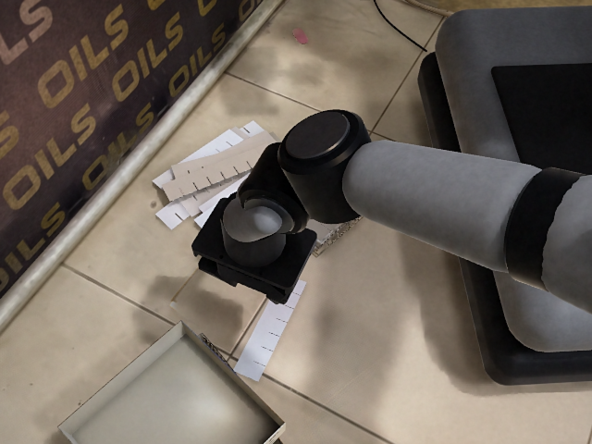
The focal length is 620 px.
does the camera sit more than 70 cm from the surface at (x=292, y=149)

No

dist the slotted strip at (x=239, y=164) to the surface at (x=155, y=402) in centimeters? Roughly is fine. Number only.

37

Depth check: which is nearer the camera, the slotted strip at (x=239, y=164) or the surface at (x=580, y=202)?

surface at (x=580, y=202)

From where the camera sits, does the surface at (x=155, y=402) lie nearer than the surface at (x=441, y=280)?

Yes

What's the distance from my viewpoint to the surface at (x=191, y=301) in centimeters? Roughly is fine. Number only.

78

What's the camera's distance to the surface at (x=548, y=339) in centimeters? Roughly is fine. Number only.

59

